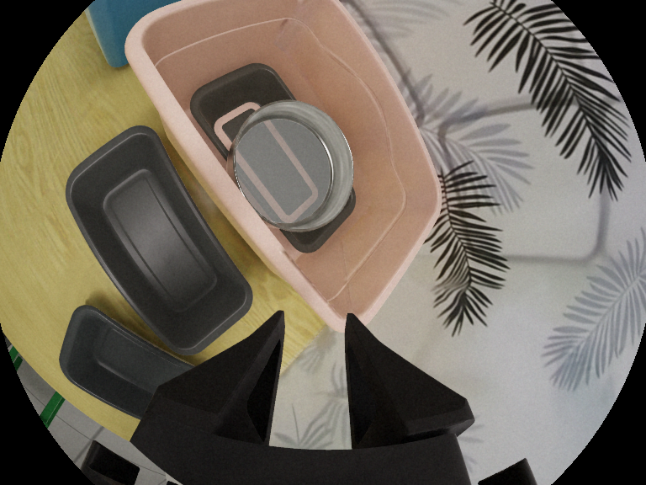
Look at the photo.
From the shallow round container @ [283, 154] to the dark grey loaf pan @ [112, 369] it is 380 millimetres.
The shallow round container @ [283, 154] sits 259 millimetres from the camera.
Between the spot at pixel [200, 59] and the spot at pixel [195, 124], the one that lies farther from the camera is the spot at pixel [195, 124].
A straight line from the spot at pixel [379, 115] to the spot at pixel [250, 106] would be 180 millimetres long.
